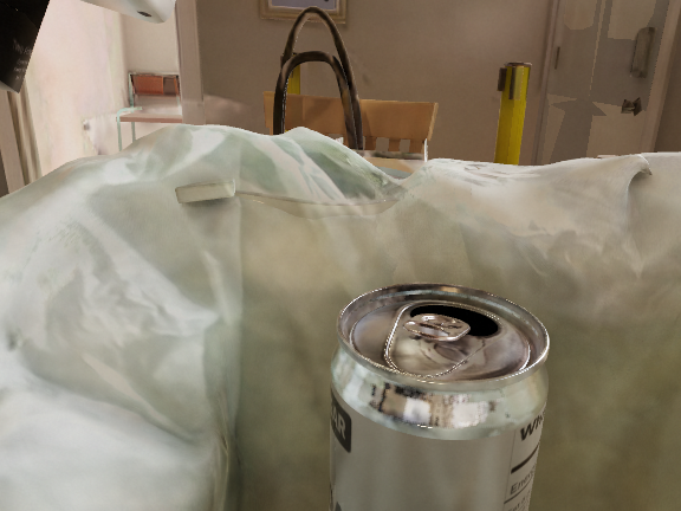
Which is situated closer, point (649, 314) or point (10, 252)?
point (10, 252)

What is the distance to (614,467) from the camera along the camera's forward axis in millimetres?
204

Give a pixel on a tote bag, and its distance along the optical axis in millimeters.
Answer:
(344, 79), 1018 millimeters

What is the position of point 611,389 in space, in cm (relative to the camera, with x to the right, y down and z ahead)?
(10.0, 4.9, 19.5)

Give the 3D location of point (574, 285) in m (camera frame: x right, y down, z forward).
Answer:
(0.080, 0.010, 0.183)

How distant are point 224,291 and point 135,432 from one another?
0.056 m

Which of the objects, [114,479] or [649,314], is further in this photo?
[649,314]

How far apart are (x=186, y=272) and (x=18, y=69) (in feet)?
0.513

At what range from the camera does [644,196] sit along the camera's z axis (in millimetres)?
188

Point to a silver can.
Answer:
[436, 414]

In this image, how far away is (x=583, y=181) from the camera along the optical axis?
0.625ft

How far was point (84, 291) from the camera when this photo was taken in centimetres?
17.3

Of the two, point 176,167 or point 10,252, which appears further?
point 176,167

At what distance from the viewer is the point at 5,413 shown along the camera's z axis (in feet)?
0.445

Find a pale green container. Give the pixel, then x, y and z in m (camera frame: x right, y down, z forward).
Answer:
[200, 189], at (-0.050, -0.023, 0.199)

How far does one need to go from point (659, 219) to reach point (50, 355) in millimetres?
197

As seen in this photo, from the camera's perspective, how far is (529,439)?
0.414 feet

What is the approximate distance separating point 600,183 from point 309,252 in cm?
10.9

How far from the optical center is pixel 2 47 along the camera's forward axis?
0.828 ft

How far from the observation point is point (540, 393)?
0.127 m
